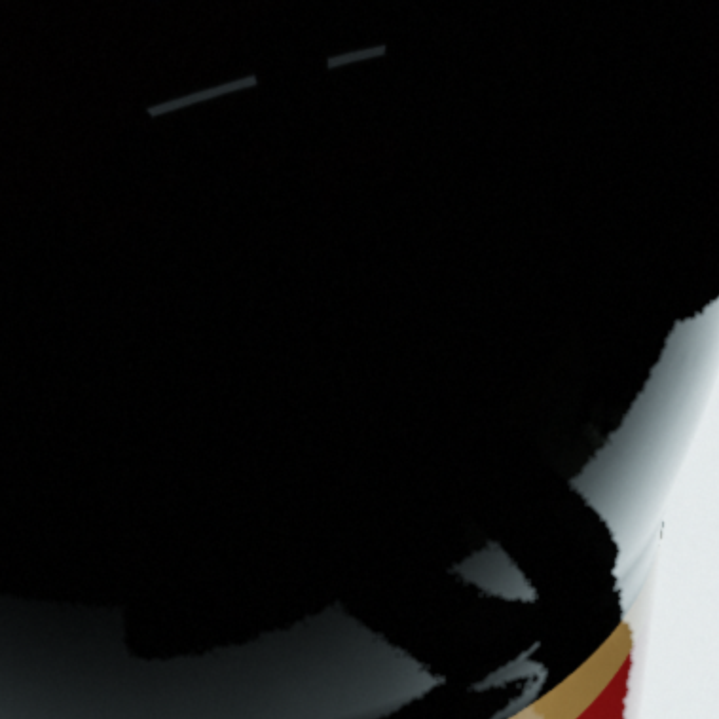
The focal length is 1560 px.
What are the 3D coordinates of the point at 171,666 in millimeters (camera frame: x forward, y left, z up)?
(62, 8, -12)

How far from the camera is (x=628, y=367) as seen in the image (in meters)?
0.066

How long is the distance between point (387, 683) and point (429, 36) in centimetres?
2.8

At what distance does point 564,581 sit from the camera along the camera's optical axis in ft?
0.233

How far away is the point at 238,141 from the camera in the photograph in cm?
5.4

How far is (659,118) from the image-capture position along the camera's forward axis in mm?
65

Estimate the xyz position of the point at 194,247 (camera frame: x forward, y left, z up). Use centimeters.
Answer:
(5.4, 0.6, 0.4)

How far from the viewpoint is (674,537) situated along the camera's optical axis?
15.61 inches

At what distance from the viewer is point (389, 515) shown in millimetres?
61

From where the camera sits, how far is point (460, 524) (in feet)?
0.206

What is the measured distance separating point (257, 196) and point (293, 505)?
1.2 cm

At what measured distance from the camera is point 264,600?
0.200 feet

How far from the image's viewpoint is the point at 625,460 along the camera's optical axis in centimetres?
6.9

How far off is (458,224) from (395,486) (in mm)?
10

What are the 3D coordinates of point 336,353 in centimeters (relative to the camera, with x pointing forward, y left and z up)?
(5.7, 0.1, 0.0)
